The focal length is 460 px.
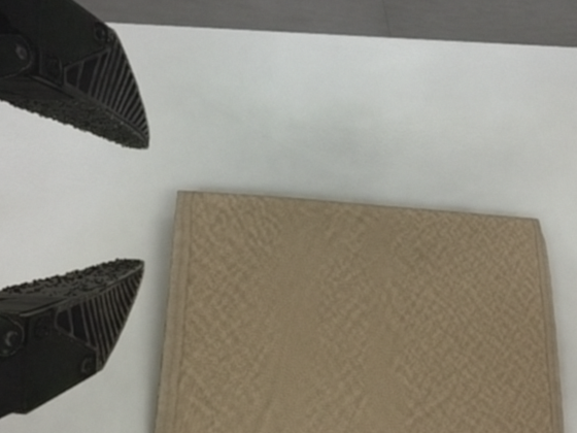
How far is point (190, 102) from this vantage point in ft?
1.40

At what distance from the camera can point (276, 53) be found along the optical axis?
46.1 cm

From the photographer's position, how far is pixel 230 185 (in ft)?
1.34

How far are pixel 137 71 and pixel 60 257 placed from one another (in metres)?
0.18

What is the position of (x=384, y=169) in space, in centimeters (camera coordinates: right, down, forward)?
(9.4, -4.5, 44.1)

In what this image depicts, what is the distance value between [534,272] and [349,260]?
0.18 m

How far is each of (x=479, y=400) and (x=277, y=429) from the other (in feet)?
0.56

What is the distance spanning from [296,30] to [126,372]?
4.367 feet

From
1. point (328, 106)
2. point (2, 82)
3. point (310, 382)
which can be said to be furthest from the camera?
point (328, 106)

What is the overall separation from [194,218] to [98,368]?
0.713 feet

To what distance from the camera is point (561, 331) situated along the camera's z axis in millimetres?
419

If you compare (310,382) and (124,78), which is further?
(310,382)

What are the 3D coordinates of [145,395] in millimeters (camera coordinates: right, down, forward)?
(-103, 130, 348)

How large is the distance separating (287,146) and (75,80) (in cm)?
30.2

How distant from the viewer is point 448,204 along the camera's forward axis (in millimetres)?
441

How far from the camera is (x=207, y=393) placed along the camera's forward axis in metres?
0.34

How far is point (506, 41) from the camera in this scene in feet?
5.30

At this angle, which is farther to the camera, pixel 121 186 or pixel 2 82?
pixel 121 186

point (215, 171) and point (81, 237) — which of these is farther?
point (215, 171)

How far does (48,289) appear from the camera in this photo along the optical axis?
15.0 cm

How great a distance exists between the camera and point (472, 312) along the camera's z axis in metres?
0.39

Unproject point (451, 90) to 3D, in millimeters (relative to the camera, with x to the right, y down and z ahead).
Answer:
(177, -137, 486)

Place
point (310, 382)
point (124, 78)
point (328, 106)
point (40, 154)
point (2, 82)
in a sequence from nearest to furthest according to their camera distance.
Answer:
point (2, 82)
point (124, 78)
point (310, 382)
point (40, 154)
point (328, 106)
